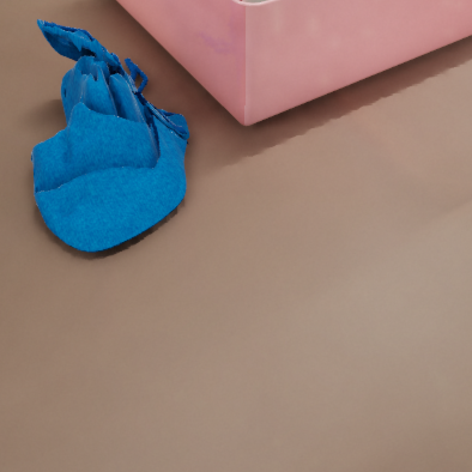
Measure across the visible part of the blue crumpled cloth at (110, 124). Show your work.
Physical size: about 12.5 cm
Opposite edges: (105, 250), (114, 53)
Size in the image = sqrt((114 - 105)^2 + (250 - 53)^2) = 197 px
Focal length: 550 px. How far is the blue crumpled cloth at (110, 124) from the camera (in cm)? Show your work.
Distance = focal length * physical size / size in the image = 550 * 12.5 / 197 = 34.9 cm
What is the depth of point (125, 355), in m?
0.283
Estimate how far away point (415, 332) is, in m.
0.311
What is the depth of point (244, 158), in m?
0.390
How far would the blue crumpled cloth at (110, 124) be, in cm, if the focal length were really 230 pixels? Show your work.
Distance = focal length * physical size / size in the image = 230 * 12.5 / 197 = 14.6 cm
